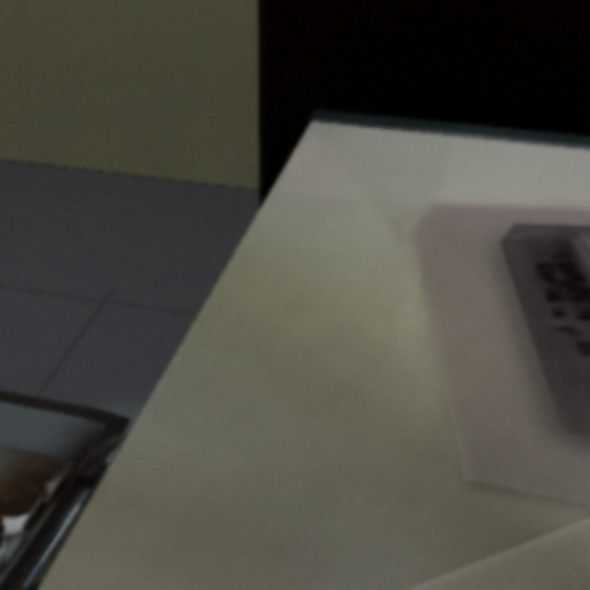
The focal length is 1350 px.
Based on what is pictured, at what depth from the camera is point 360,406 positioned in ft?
1.297

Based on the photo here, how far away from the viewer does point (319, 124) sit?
22.77 inches

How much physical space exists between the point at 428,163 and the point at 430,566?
244 millimetres

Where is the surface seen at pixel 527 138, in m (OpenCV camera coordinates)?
(0.096, -0.064, 0.568)

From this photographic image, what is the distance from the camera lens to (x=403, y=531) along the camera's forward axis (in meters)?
0.346

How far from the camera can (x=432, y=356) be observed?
1.378ft

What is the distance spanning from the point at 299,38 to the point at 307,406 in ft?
0.953

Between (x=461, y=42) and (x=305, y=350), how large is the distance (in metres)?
0.252

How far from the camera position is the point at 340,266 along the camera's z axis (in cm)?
46.9

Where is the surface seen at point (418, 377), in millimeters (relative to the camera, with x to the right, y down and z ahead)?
(37, 25, 410)

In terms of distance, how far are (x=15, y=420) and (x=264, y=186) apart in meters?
1.231

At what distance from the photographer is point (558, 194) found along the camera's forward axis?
1.718 feet

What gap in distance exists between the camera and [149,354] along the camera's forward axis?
6.721 feet

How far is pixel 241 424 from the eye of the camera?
385 mm

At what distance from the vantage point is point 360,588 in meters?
0.326

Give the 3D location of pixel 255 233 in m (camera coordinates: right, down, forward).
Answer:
(-0.014, -0.022, 0.490)
